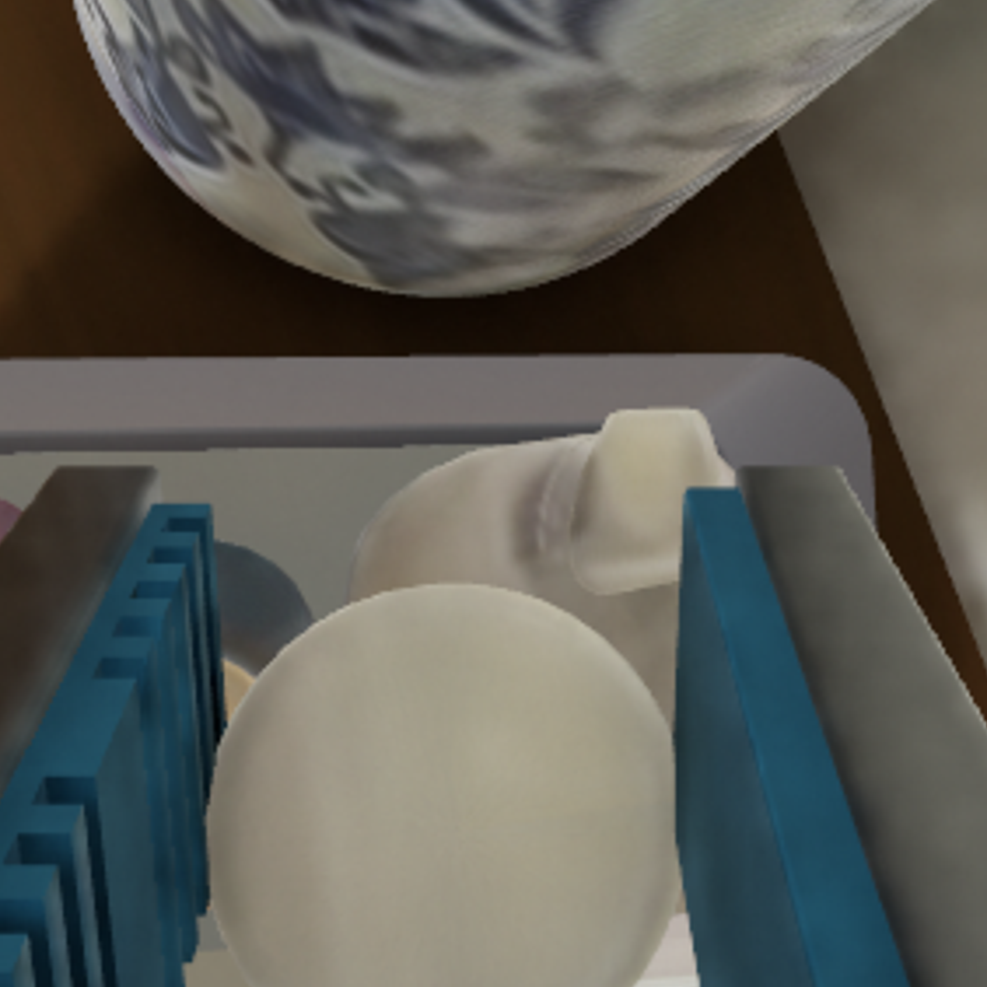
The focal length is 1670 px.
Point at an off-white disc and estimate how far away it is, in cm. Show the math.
Location: (372, 789)
Edge pixels: (207, 847), (675, 820)
Apparent span = sqrt((675 - 207)^2 + (847 - 820)^2) = 469 px
Actual span: about 2.7 cm
Depth = focal length * actual span / apparent span = 1670 * 2.7 / 469 = 9.6 cm
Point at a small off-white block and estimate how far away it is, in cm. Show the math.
Location: (652, 484)
Edge pixels: (595, 594), (684, 410)
Apparent span = sqrt((684 - 595)^2 + (594 - 410)^2) = 204 px
Actual span: about 1.9 cm
Depth = focal length * actual span / apparent span = 1670 * 1.9 / 204 = 15.6 cm
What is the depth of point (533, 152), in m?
0.119
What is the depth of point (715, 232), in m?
0.184
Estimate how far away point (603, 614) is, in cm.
15.6
